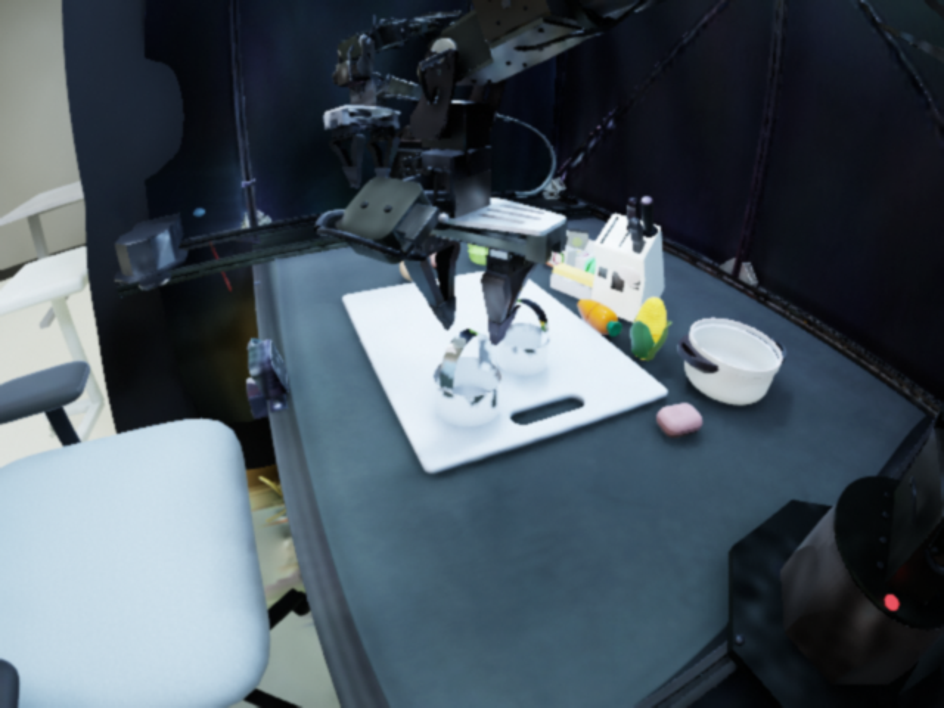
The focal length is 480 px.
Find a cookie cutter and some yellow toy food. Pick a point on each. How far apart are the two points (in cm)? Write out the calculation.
Cookie cutter: pixel (443, 379), depth: about 41.7 cm
Yellow toy food: pixel (648, 326), depth: about 52.0 cm
Difference in the image plane: about 23.2 cm
Depth difference = 52.0 - 41.7 = 10.3 cm
Straight-line distance = sqrt(difference in the image plane^2 + depth difference^2) = sqrt(23.2^2 + 10.3^2) = 25.4 cm
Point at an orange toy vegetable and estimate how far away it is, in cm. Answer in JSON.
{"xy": [589, 309], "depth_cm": 59.5}
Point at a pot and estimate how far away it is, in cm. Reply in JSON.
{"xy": [714, 366], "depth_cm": 45.7}
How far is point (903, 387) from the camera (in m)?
0.488
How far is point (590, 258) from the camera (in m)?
0.751
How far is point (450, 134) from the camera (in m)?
0.312
